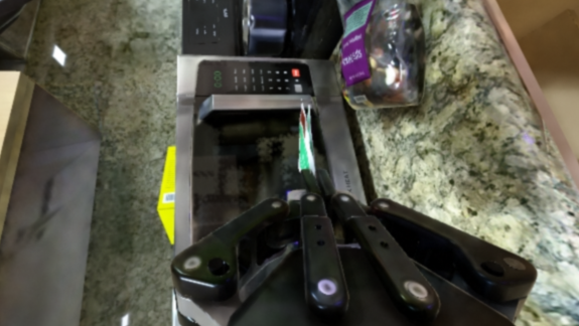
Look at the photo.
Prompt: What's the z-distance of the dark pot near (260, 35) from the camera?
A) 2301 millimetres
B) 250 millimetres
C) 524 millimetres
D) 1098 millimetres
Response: C

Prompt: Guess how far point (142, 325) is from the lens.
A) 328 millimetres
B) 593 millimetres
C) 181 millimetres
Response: B

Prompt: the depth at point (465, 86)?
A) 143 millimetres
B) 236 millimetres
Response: B

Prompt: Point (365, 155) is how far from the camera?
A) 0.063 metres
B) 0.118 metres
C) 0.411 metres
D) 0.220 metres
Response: C

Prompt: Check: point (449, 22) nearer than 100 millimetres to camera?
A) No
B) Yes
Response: A

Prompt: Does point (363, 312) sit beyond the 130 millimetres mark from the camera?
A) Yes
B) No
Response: B

